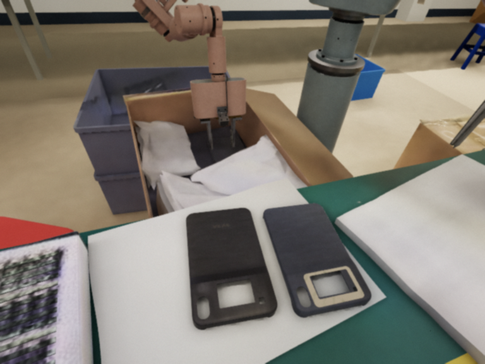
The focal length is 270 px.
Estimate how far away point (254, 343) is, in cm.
36.8
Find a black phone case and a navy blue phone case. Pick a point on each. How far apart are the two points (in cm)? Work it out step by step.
Black phone case: at (232, 249), depth: about 45.8 cm
Navy blue phone case: at (319, 248), depth: about 47.1 cm
Offset across the image: about 15.0 cm
Depth offset = 47.1 - 45.8 = 1.3 cm
Straight-line distance = sqrt(offset across the image^2 + depth offset^2) = sqrt(15.0^2 + 1.3^2) = 15.1 cm
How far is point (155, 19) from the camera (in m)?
0.823
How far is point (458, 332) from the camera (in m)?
0.380
